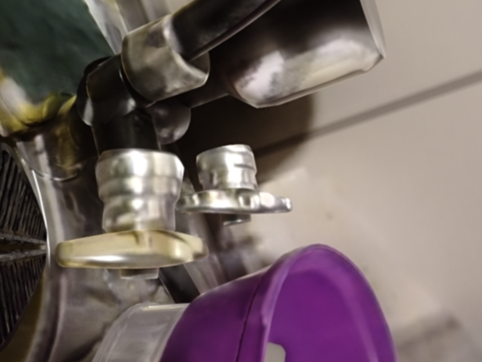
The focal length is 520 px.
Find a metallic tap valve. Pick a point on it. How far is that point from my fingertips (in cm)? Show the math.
Where the fingertips would meet: pixel (35, 247), depth ≈ 19.3 cm
Metallic tap valve: pixel (122, 245), depth ≈ 19.0 cm
Forward = object depth - fingertip depth = 19.0 - 19.3 = -0.3 cm
Right of the fingertips ≈ 3.3 cm
Down from the fingertips ≈ -0.1 cm
Distance = √(forward² + right² + down²) = √((-0.3)² + 3.3² + (-0.1)²) = 3.3 cm
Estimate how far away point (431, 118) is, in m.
0.282
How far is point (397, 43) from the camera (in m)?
0.277
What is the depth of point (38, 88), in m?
0.257
